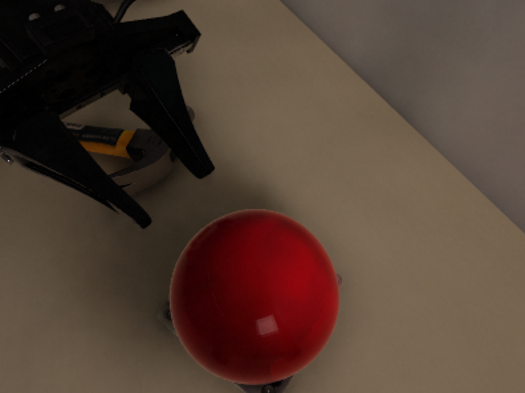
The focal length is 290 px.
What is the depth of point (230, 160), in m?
0.270
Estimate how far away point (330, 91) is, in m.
0.336
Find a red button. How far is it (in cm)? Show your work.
Position in the image: (264, 266)
Opposite edges: (200, 365), (308, 229)
Size in the image = sqrt((308 - 200)**2 + (365 - 229)**2) = 174 px
Real size ~ 8.2 cm
Depth = focal length * real size / size in the image = 290 * 8.2 / 174 = 13.7 cm
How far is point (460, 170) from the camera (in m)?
0.270
